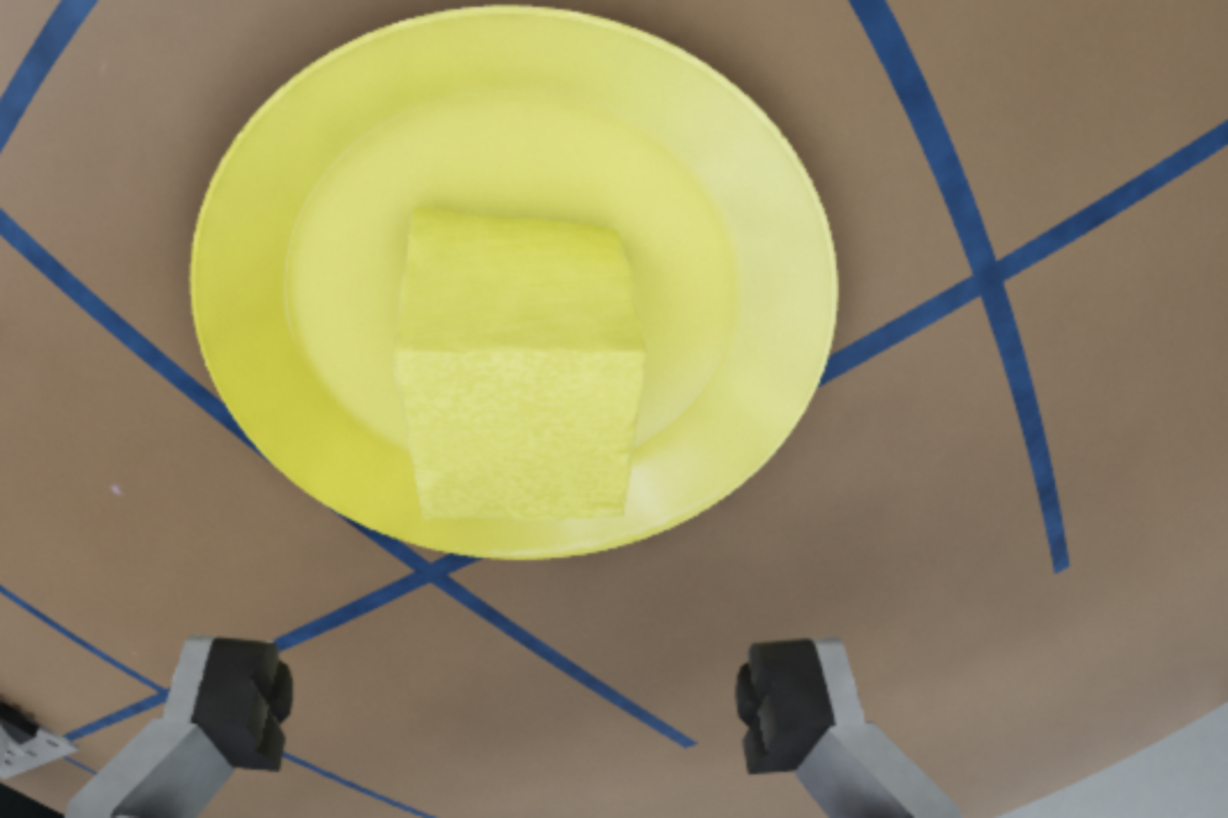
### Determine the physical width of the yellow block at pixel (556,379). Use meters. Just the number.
0.054

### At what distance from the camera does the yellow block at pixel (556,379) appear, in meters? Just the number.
0.158

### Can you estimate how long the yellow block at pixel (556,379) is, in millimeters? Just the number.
79

